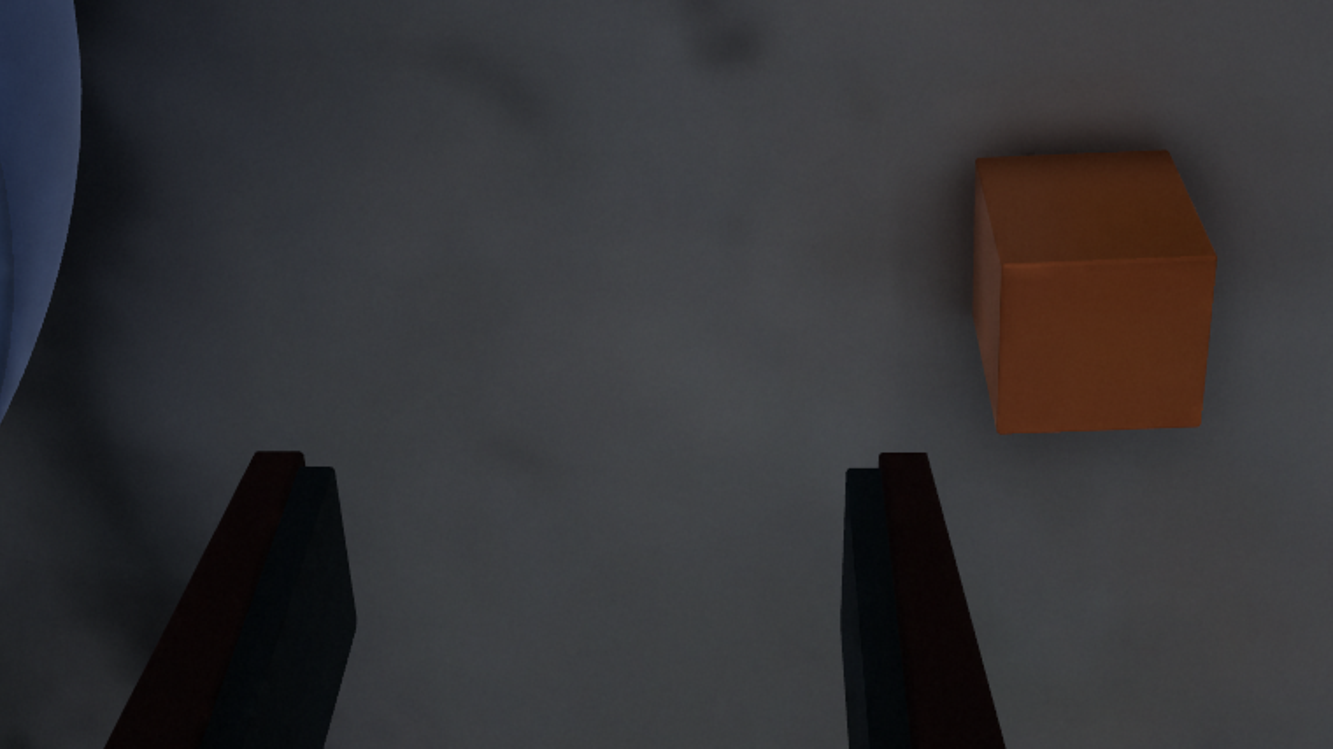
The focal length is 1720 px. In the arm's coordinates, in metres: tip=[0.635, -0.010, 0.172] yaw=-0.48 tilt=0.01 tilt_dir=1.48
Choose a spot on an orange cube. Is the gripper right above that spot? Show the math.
Orange cube: at (1114, 239)
Spot straight below the gripper: (647, 97)
Offset right in the image ≈ 0.062 m
Offset up in the image ≈ -0.008 m
Image right, in the arm's axes = (cos(yaw), sin(yaw)) = (cos(-0.48), sin(-0.48)) = (0.887, -0.462)
Image up, in the arm's axes = (-sin(yaw), cos(yaw)) = (0.462, 0.887)
Move = offset right × image right + offset up × image up = 0.062 × (0.887, -0.462) + (-0.008) × (0.462, 0.887) = (0.051, -0.036) m
Goal = tip + move = (0.635, -0.010) + (0.051, -0.036) = (0.686, -0.046) m
Length of the move = √(0.051² + (-0.036)²) = 0.062 m
Lined up (within 0.02 m)? 0.062 ≥ 0.02, so no
